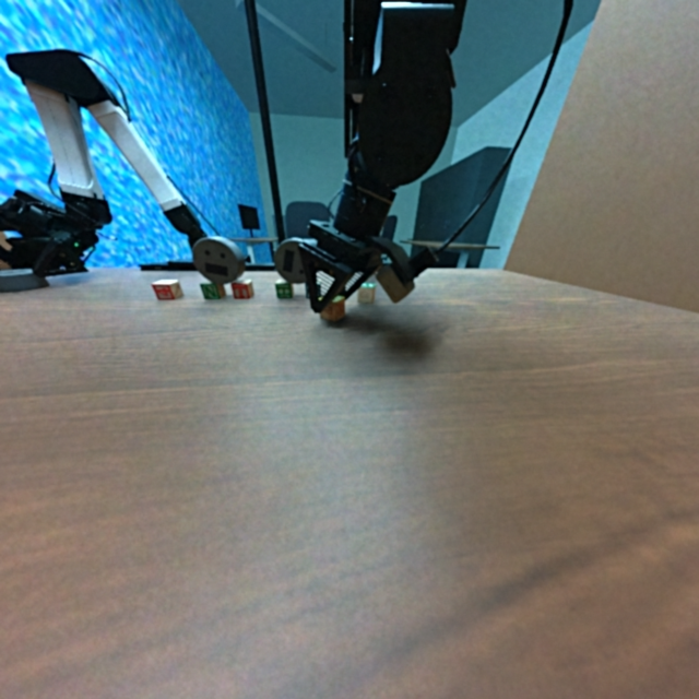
the point at [31, 437] or the clock @ [221, 269] farther away ... the clock @ [221, 269]
the point at [388, 54] z-depth ... 0.11 m
viewer distance to the point at [135, 353] ... 0.22 m
